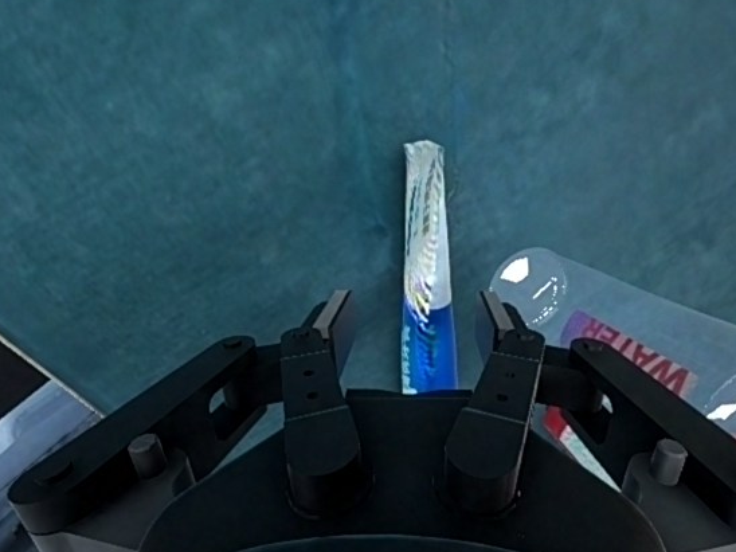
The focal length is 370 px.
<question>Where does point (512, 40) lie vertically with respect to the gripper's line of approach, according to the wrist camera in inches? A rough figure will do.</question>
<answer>5 in up</answer>
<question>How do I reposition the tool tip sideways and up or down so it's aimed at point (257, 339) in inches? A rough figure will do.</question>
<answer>4 in left, then 2 in down</answer>
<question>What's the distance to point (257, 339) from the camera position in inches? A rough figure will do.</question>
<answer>9 in</answer>
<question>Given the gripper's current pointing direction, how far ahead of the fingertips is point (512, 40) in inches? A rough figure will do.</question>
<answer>4 in</answer>
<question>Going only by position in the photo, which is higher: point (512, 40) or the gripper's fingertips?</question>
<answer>point (512, 40)</answer>
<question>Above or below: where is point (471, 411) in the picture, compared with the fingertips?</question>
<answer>below</answer>
